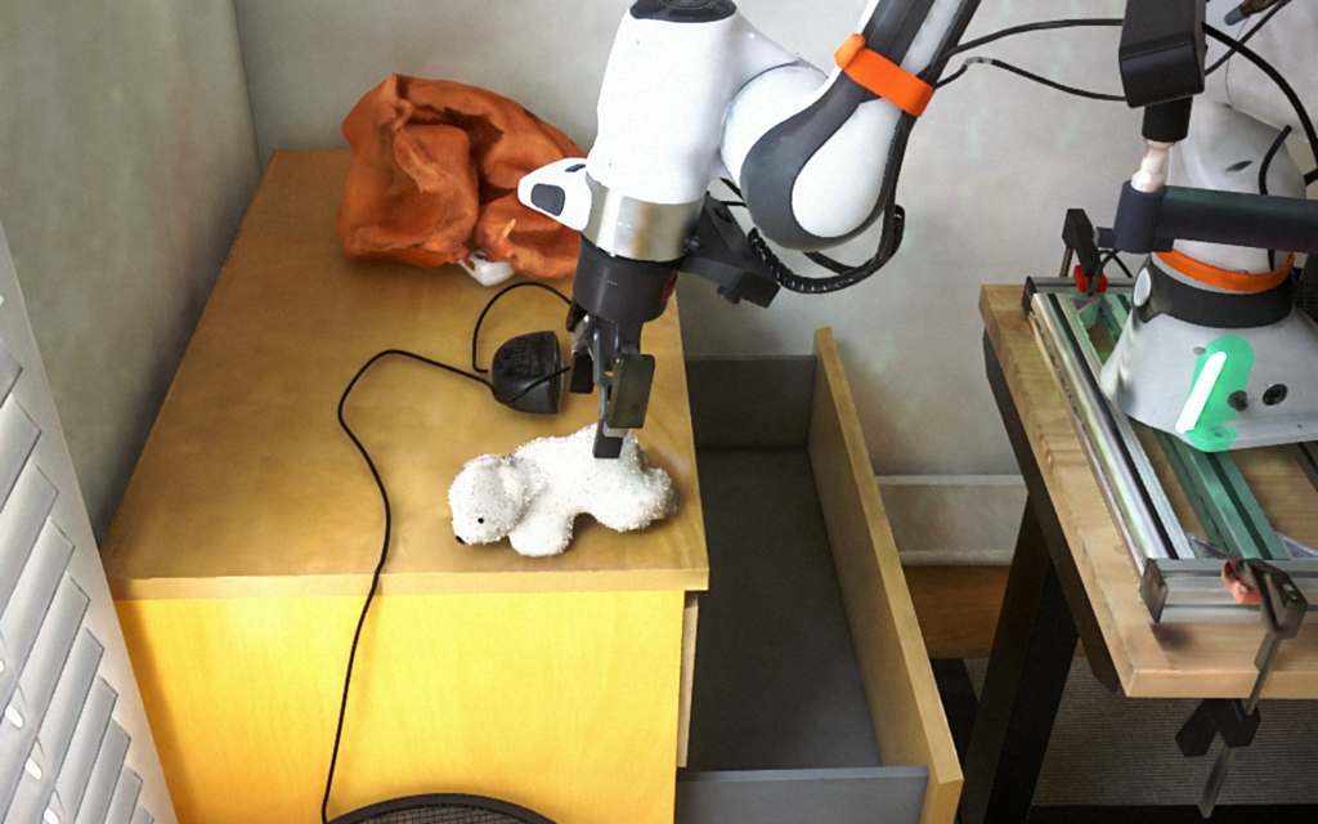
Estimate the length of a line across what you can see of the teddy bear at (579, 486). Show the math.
Real size ≈ 17.0 cm
Edges: (453, 524), (651, 466)
Apparent size = √((651 − 453)² + (524 − 466)²) = 206 px
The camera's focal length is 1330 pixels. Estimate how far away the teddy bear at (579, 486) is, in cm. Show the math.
Depth = focal length × real size / apparent size = 1330 × 17.0 / 206 = 109.8 cm
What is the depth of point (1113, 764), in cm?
187.2
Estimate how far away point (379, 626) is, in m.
1.086
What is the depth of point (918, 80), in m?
0.826
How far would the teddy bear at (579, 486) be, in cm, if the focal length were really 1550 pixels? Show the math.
Depth = focal length × real size / apparent size = 1550 × 17.0 / 206 = 127.9 cm
